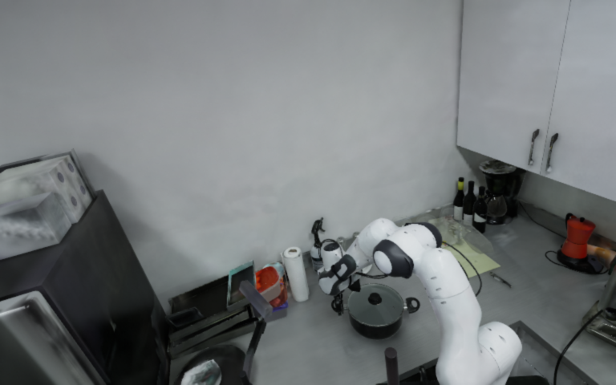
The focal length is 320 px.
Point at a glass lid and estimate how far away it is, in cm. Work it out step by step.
Pixel: (387, 301)
Opposite edges: (347, 305), (404, 305)
Span in pixels = 404 - 347 = 57 px
True span ≈ 24.2 cm
Distance = focal length * true span / span in pixels = 320 * 24.2 / 57 = 135.9 cm
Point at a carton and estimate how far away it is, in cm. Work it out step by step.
Pixel: (46, 220)
Opposite edges: (23, 198), (38, 249)
Span in pixels = sqrt((38 - 23)^2 + (249 - 198)^2) = 53 px
True span ≈ 17.1 cm
Distance = focal length * true span / span in pixels = 320 * 17.1 / 53 = 103.2 cm
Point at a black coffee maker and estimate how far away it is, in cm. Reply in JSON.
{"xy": [508, 189], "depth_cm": 188.4}
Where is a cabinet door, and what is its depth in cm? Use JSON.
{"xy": [517, 131], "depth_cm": 147.8}
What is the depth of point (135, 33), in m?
1.214
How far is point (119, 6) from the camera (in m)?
1.168
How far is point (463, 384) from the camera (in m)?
0.756
